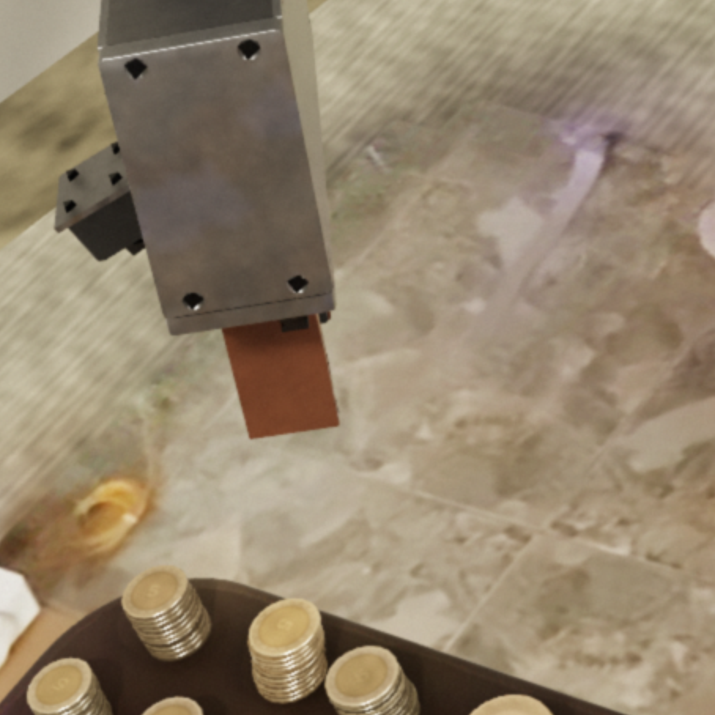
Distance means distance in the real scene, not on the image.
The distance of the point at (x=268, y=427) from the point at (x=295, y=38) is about 12.9 cm.
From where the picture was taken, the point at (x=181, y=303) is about 51.0 cm away.
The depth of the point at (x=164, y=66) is 46.8 cm.
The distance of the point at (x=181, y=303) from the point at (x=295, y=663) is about 17.4 cm.
